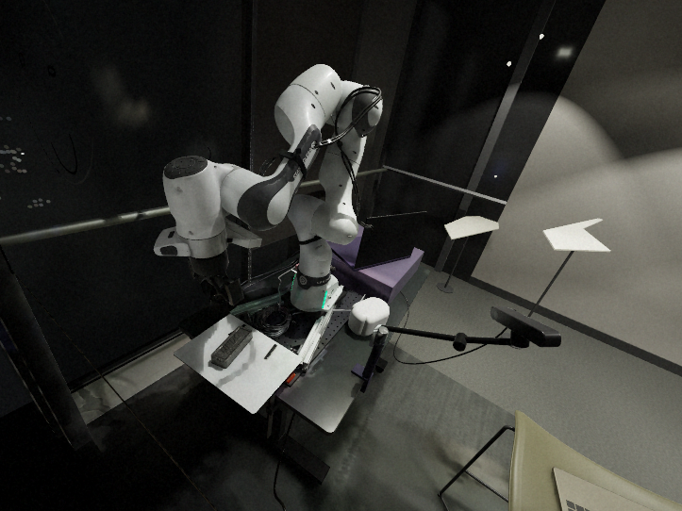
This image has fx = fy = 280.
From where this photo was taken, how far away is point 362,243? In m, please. Approximately 1.11 m.
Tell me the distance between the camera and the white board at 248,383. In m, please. About 0.74 m from the camera.
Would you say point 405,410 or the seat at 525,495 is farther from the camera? Point 405,410 is the farther one.
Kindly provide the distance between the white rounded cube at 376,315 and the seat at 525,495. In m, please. Roughly 0.60 m.
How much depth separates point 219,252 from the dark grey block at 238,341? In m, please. 0.24 m.
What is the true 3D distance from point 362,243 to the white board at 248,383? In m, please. Approximately 0.63 m.
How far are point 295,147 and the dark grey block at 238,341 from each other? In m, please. approx 0.56 m
